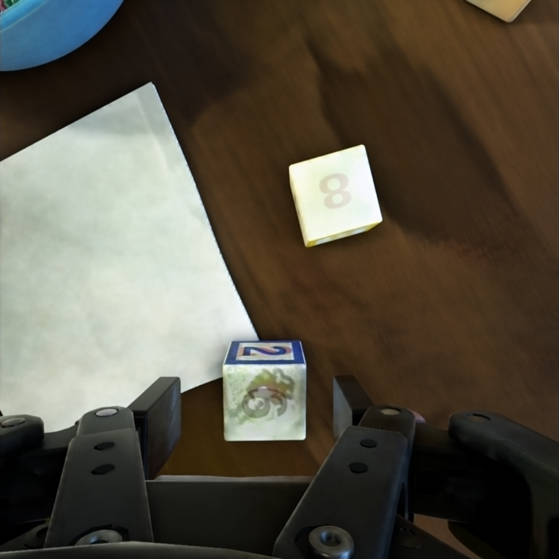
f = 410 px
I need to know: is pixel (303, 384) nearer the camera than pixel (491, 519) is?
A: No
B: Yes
A
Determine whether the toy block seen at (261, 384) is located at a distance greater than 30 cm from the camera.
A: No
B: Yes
A
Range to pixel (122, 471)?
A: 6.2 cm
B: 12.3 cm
A
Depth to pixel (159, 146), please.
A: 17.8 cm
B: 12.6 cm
A
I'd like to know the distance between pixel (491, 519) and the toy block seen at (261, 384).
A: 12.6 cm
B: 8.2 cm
B
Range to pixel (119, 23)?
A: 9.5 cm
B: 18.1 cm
B
